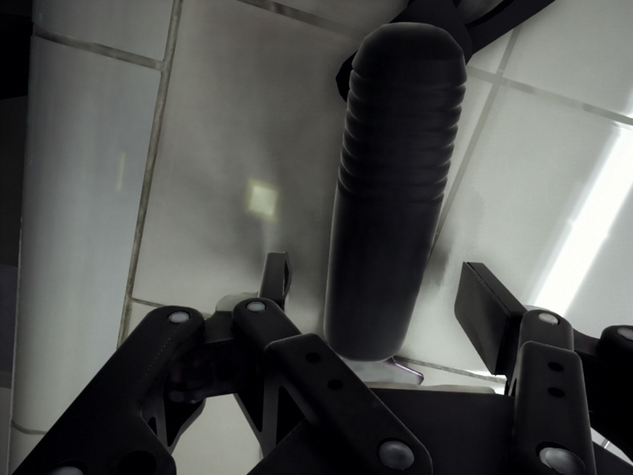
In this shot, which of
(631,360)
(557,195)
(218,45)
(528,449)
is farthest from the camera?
(557,195)

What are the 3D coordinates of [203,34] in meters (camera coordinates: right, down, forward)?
(-0.035, -0.063, 0.146)

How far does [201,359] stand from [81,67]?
99 mm

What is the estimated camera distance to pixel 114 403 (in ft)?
0.27

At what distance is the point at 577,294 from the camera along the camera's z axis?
7.25 inches

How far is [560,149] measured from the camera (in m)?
0.16

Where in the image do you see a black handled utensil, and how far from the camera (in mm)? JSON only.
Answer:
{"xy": [386, 92], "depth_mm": 107}

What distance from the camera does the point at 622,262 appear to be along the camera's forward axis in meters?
0.18

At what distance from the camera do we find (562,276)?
0.593 feet

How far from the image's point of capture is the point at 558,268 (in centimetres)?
18.0

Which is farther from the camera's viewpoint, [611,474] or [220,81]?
[220,81]

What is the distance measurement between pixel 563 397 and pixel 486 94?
10.3 centimetres

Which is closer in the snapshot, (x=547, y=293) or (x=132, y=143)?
(x=132, y=143)

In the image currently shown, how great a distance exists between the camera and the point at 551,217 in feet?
0.56

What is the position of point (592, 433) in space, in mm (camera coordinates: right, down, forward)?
(123, 87, 210)

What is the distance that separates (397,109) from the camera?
0.357 feet

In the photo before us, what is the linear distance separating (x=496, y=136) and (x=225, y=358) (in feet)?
0.38

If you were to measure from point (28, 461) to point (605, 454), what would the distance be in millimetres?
96
